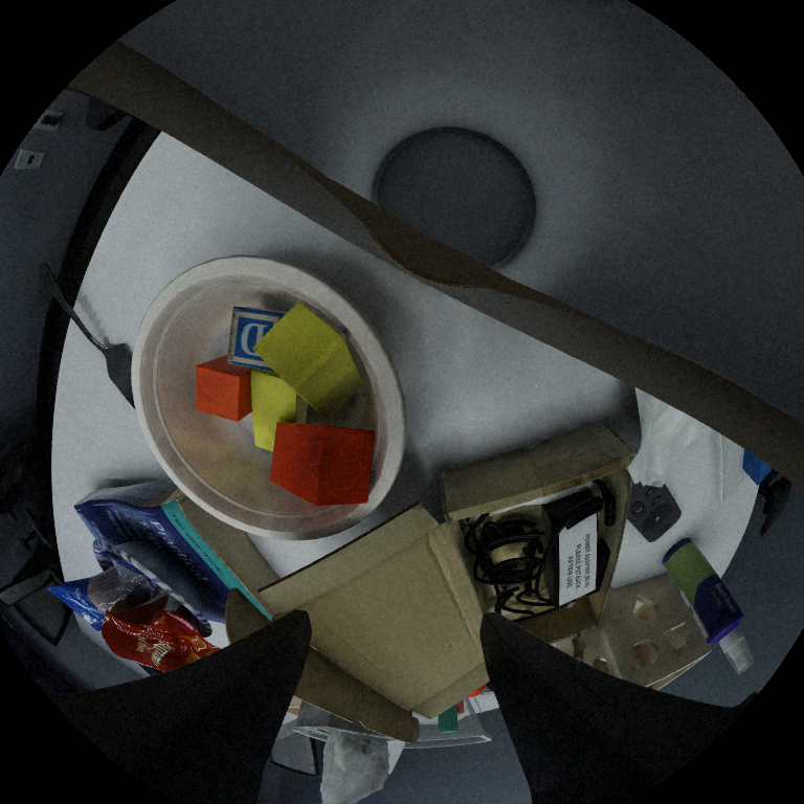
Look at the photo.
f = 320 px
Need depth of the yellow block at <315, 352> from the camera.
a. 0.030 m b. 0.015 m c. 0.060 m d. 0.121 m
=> d
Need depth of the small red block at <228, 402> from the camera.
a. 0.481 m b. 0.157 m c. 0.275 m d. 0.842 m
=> b
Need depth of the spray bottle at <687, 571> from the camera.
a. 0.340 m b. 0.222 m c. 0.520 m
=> b
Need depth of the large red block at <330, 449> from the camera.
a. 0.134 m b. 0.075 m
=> a
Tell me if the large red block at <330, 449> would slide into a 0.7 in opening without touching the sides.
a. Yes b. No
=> b
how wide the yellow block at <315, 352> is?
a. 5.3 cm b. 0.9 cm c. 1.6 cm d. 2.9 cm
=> d
